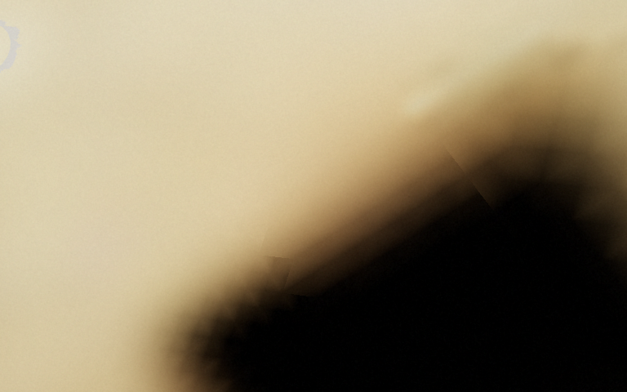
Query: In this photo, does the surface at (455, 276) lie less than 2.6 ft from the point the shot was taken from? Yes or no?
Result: No.
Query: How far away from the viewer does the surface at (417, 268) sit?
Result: 5.9 ft.
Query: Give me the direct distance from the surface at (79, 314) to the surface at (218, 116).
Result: 1.5 ft.
